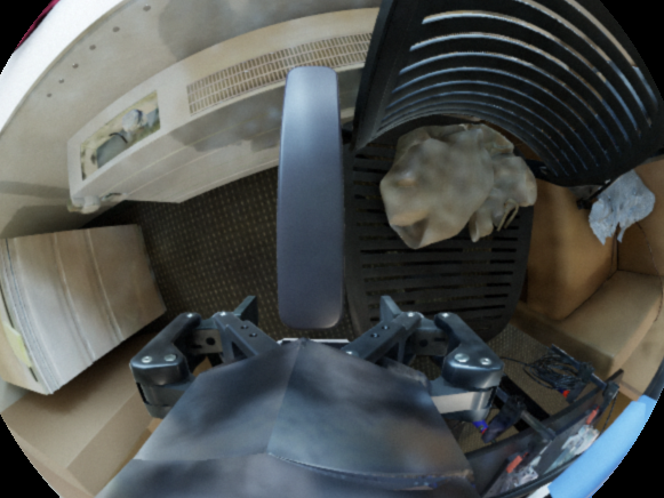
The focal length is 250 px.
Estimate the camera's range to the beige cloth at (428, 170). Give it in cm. Roughly 37.4 cm.
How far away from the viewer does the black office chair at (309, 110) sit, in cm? It's about 19.0 cm away.
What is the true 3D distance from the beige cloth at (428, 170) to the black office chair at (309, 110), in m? About 0.253 m apart.
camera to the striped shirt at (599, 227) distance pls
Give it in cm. 46.8 cm.
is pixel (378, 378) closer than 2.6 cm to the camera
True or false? false
